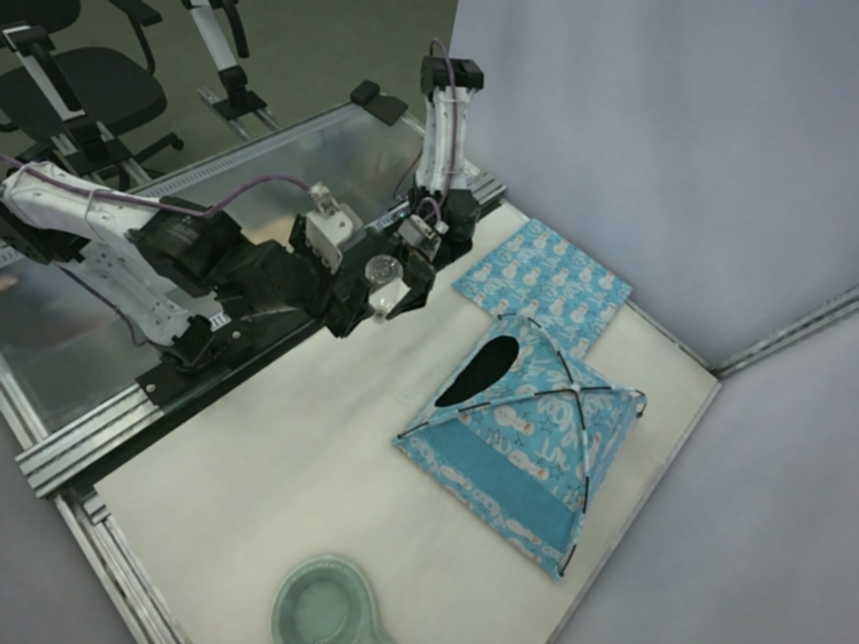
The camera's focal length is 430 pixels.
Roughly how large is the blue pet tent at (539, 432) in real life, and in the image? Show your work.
True size ≈ 33.8 cm
Edges: (473, 512), (593, 368)
Size in the image = √((593 − 473)² + (512 − 368)²) = 187 px
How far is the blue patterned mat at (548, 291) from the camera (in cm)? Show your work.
True size ≈ 33.7 cm
Edges: (492, 251), (603, 330)
Size in the image = √((603 − 492)² + (330 − 251)²) = 136 px
Depth = focal length × true size ÷ size in the image = 430 × 33.7 ÷ 136 = 106.6 cm
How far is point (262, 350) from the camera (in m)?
0.896
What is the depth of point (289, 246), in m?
1.032
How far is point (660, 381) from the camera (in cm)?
100.9
